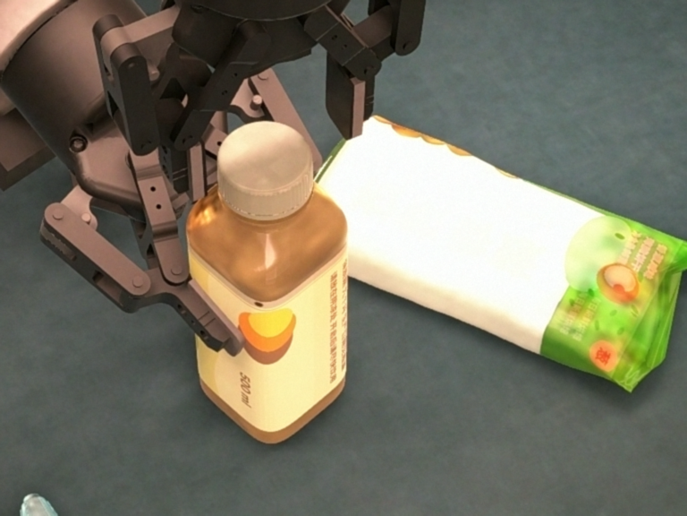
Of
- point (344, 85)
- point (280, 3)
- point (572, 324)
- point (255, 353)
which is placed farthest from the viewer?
point (572, 324)

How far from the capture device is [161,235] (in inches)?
39.47

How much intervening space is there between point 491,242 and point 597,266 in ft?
0.18

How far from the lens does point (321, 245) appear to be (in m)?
0.97

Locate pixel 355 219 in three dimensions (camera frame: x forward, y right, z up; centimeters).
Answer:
(111.5, 0.6, 2.0)

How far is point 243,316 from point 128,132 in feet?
0.48

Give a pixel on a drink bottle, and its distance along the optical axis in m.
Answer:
(290, 310), 0.981 m

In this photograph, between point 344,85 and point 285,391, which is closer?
point 344,85

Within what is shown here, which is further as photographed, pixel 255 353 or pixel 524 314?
pixel 524 314

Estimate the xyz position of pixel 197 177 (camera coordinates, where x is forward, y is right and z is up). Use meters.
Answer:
(0.910, -0.060, 0.033)

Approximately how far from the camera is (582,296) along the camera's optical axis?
109.1cm

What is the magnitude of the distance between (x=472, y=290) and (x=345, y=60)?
0.764 feet

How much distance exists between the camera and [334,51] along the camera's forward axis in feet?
2.89

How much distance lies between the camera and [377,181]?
112.9 cm

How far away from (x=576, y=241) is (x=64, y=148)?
26.7 centimetres

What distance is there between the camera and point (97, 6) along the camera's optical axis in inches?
39.84

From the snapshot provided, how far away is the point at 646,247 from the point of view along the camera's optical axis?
1.11 m

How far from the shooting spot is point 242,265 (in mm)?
957
